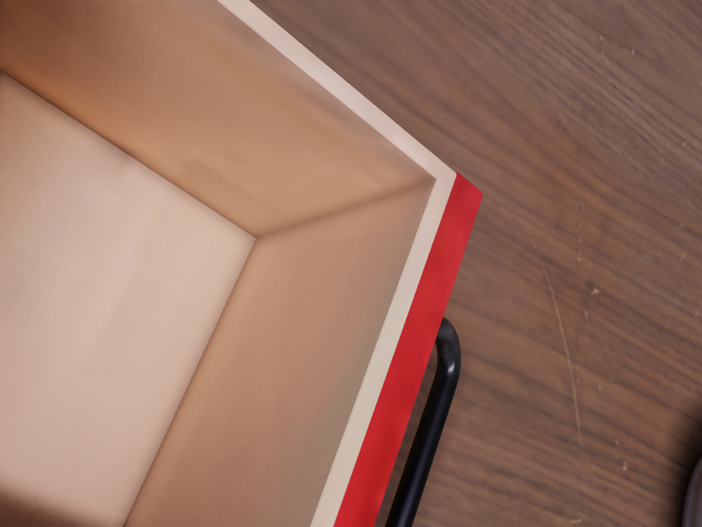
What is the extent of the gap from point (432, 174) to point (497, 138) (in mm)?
150

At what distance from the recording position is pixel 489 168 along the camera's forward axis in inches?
12.00

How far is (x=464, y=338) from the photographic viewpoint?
282mm

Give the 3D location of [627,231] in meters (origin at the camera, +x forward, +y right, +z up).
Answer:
(0.342, 0.126, 0.014)

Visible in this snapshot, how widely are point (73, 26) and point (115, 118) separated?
35mm

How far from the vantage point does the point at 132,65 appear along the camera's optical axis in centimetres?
17.4

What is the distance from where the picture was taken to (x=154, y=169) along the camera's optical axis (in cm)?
22.0

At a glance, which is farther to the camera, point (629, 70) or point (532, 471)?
point (629, 70)

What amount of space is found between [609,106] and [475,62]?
8.1cm

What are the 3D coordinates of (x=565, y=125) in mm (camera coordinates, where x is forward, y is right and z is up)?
(334, 95, 61)

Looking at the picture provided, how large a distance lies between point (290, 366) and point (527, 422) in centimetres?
14.4

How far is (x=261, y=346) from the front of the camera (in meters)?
0.20

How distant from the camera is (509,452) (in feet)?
0.93

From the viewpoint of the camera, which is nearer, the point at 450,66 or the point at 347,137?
the point at 347,137

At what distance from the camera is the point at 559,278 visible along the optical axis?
31.4 centimetres

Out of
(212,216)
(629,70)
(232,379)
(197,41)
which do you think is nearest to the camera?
(197,41)

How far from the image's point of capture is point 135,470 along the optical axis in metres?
0.21

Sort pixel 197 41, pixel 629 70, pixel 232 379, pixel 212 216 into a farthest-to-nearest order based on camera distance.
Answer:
1. pixel 629 70
2. pixel 212 216
3. pixel 232 379
4. pixel 197 41

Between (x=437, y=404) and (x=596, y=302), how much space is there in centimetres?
11.8

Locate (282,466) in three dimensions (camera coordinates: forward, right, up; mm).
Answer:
(157, -14, -43)

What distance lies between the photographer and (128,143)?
211mm

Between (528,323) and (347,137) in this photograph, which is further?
(528,323)

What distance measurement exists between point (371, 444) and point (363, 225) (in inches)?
2.30
